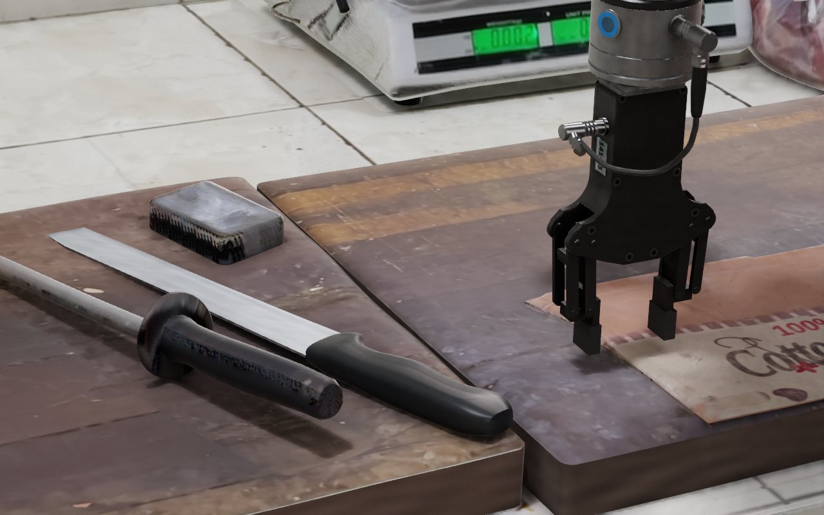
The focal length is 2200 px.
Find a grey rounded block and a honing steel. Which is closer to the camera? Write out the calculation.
Grey rounded block: pixel (236, 224), depth ≈ 130.9 cm
Honing steel: pixel (173, 354), depth ≈ 115.4 cm
Comparison: 115.4 < 130.9
Closer to the camera: honing steel
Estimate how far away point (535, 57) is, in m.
1.668
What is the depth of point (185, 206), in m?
1.333
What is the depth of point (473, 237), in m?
1.349
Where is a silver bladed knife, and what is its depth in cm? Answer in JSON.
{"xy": [436, 388], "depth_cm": 112.3}
